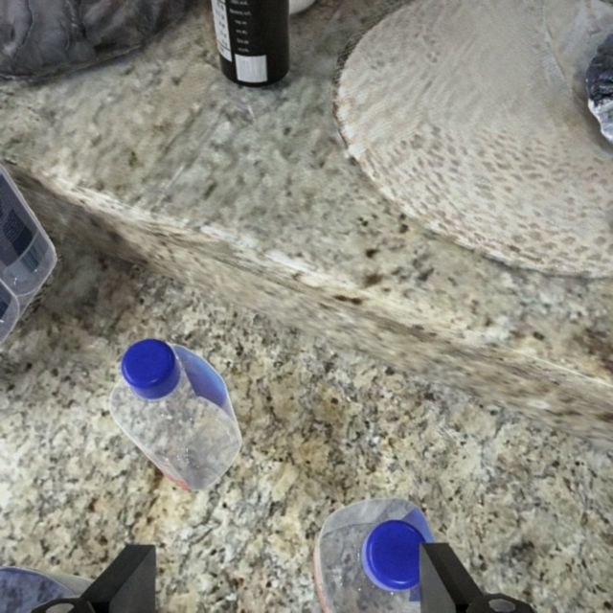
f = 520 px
> For the point at 138,80 and the blue capped water bottle @ 213,441, which is farther from the camera?
The point at 138,80, by depth.
> How far is the point at 540,593 from where the picture was taken? Measure in metres. A rough figure will do.
0.39 m.
> Distance of the point at 158,548 from camera < 0.3 m? (Y/N)
N
> how far away is the point at 14,57 from the camera in this shot
Measure in metres. A rough figure will do.
0.45 m, roughly.
